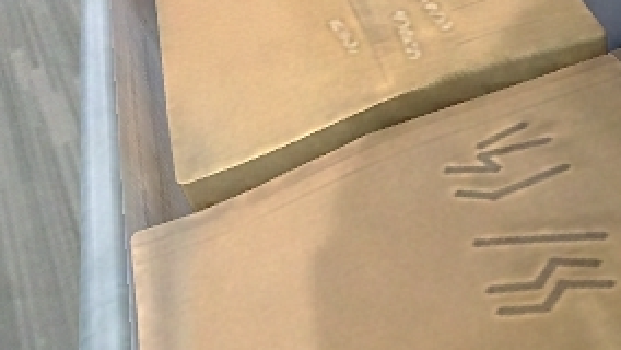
**Question:** i need the depth for point (392,246)
[millimeters] Answer in JSON.
**Answer:** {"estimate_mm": 231}

**Question:** i need the depth for point (368,51)
[millimeters] Answer in JSON.
**Answer:** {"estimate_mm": 293}

**Question:** i need the depth for point (512,73)
[millimeters] Answer in JSON.
**Answer:** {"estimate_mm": 273}

**Question:** i need the depth for point (475,145)
[millimeters] Answer in JSON.
**Answer:** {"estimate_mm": 248}

**Question:** i need the depth for point (375,38)
[millimeters] Answer in JSON.
**Answer:** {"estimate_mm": 297}

**Question:** i need the depth for point (326,97)
[millimeters] Answer in JSON.
**Answer:** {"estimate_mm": 286}

**Question:** What's the depth of point (619,322) in this frame? [millimeters] Answer in JSON.
**Answer:** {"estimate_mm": 189}

**Question:** In three-dimensional space, how far apart are point (392,246) and point (619,322)? [millimeters] Answer in JSON.
**Answer:** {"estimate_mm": 66}

